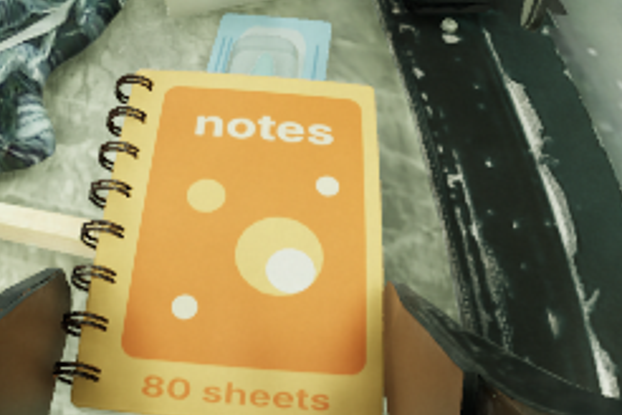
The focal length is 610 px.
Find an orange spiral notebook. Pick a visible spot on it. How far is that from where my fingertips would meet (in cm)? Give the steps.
Where the fingertips would meet: pixel (222, 270), depth ≈ 14.4 cm
Orange spiral notebook: pixel (249, 196), depth ≈ 16.0 cm
Ahead = object depth − fingertip depth = 16.0 − 14.4 = 1.6 cm
Right of the fingertips ≈ 0.7 cm
Down from the fingertips ≈ -2.0 cm
Distance = √(ahead² + right² + down²) = √(1.6² + 0.7² + (-2.0)²) = 2.7 cm
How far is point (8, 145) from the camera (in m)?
0.336
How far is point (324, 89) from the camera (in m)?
0.176
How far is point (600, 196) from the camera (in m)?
0.310
